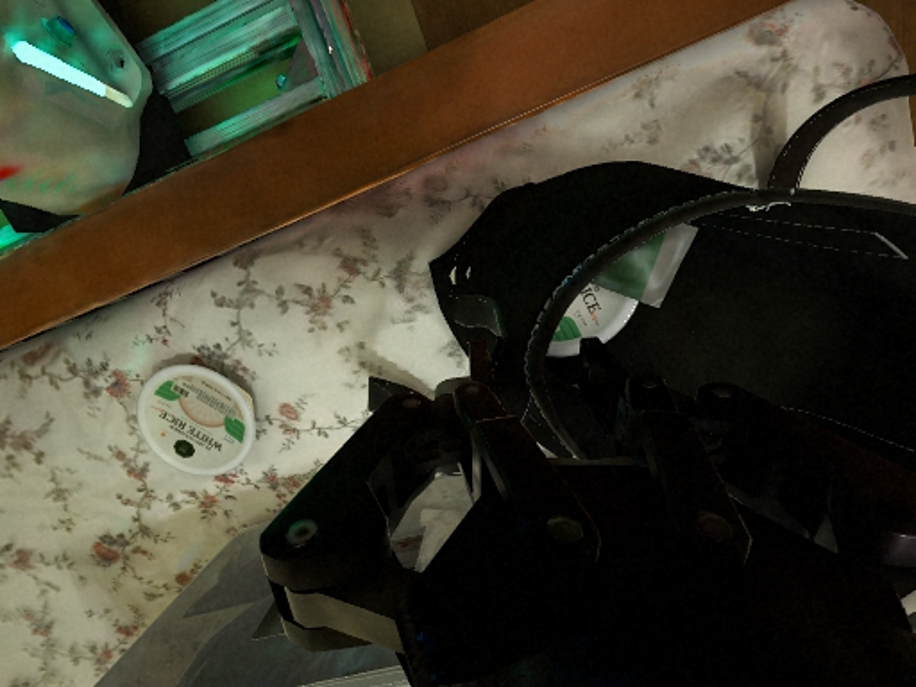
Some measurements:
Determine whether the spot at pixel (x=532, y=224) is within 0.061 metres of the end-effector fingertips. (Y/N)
N

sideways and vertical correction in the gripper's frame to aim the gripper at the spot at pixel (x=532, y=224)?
0.023 metres to the right, 0.036 metres up

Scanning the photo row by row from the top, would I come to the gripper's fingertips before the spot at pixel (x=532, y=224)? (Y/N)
N

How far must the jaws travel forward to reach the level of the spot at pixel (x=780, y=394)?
0.182 metres

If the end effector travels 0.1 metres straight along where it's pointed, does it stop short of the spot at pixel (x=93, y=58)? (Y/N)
Y

